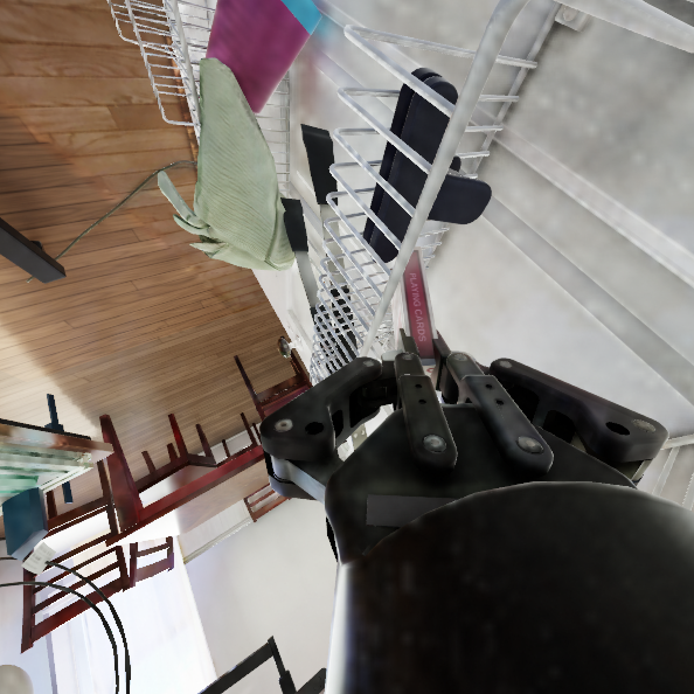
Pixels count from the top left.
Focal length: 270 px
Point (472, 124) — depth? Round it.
Depth: 18 cm.
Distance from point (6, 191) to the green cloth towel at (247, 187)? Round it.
That's roughly 108 cm.
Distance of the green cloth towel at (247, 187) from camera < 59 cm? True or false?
true
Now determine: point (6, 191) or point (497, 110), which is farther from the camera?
Point (6, 191).
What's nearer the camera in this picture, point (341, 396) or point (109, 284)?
Point (341, 396) is closest.
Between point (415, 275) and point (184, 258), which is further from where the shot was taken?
point (184, 258)
